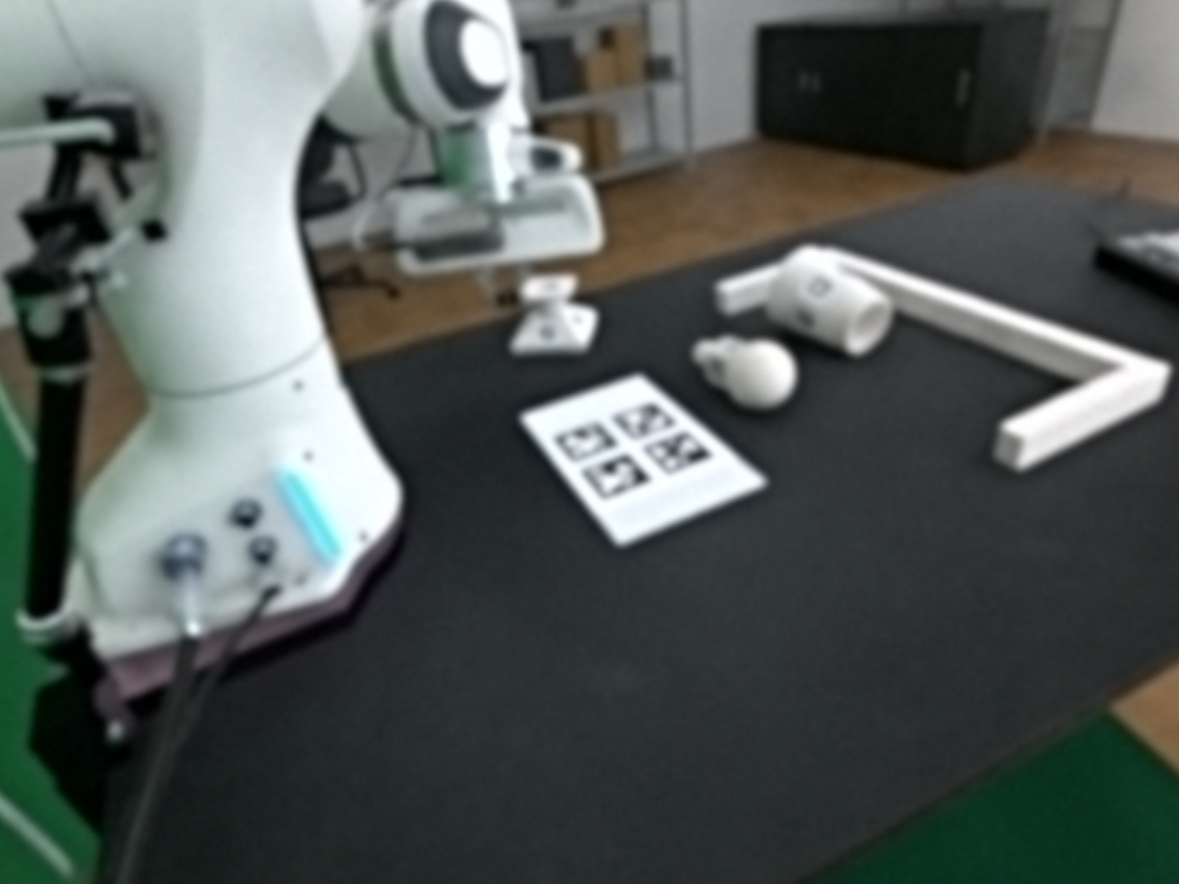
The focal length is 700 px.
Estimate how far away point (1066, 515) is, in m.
0.489
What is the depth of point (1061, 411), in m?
0.541
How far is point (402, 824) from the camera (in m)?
0.363
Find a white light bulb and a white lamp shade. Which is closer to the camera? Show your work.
White light bulb: pixel (771, 370), depth ≈ 61.4 cm
White lamp shade: pixel (837, 303), depth ≈ 68.9 cm
Depths: 61.4 < 68.9
Closer to the camera: white light bulb
